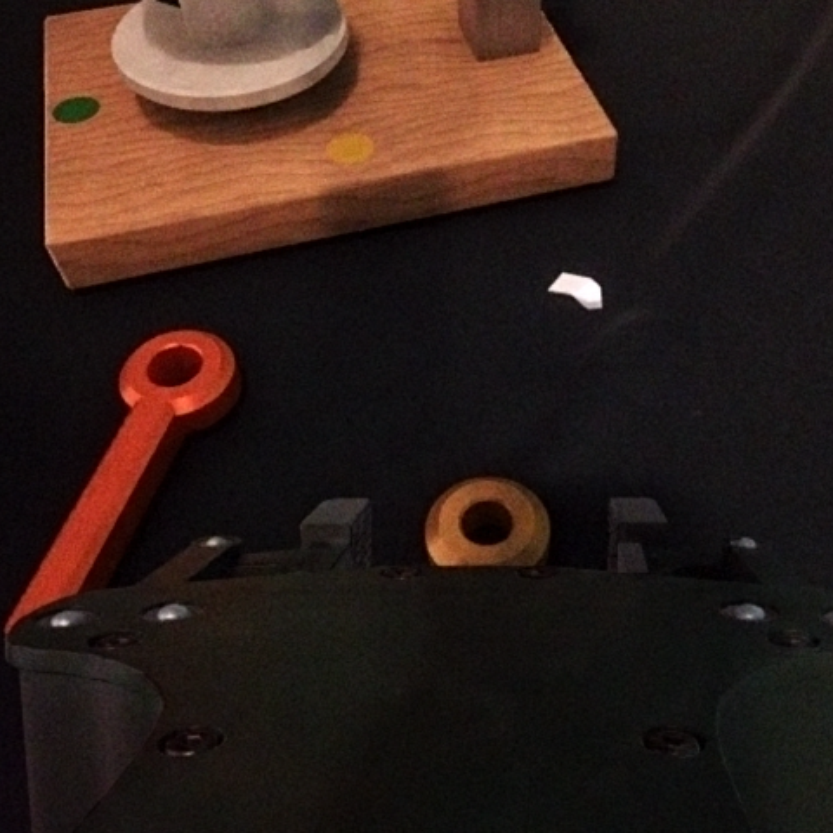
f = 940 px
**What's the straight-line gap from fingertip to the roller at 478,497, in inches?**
1.2

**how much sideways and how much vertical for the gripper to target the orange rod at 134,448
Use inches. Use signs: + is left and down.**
[3.0, -0.5]

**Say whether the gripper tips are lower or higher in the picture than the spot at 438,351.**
lower

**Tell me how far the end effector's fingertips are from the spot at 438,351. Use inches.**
3.3

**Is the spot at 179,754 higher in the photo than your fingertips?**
no

